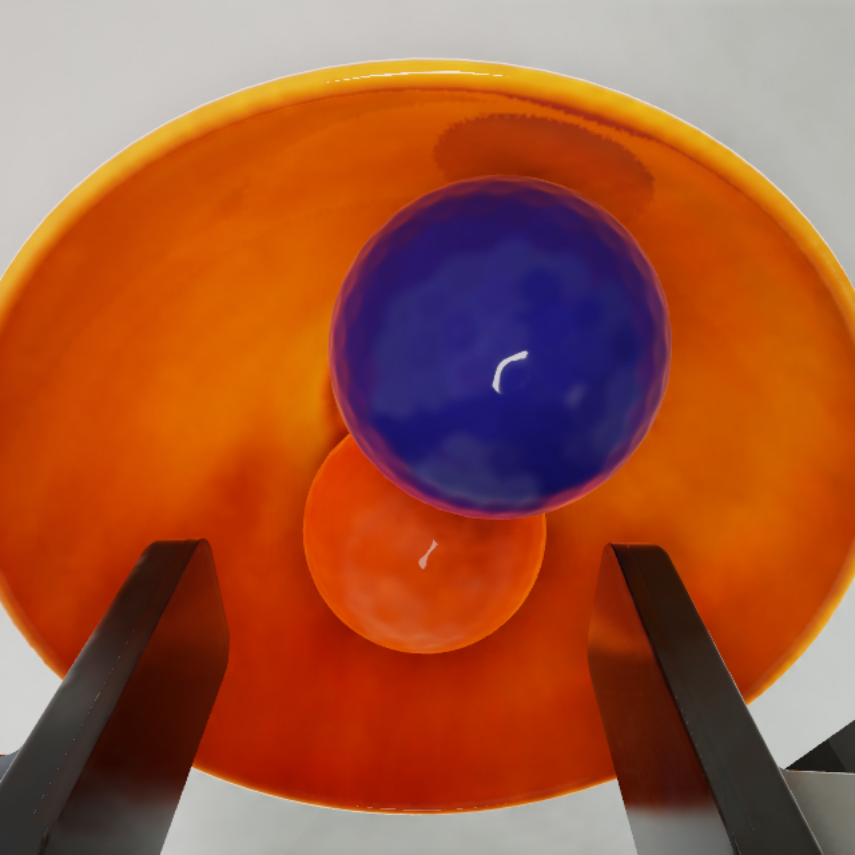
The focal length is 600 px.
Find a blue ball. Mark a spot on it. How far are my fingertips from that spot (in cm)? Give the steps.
Where the fingertips would meet: at (408, 581), depth ≈ 8.1 cm
Blue ball: at (532, 404), depth ≈ 5.8 cm
Ahead = object depth - fingertip depth = 5.8 - 8.1 = -2.3 cm
Right of the fingertips ≈ 1.3 cm
Down from the fingertips ≈ -2.3 cm
Total distance = sqrt(ahead^2 + right^2 + down^2) = sqrt((-2.3)^2 + 1.3^2 + (-2.3)^2) = 3.5 cm
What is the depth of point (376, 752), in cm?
11.3
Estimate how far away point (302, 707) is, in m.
0.114
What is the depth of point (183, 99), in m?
0.098
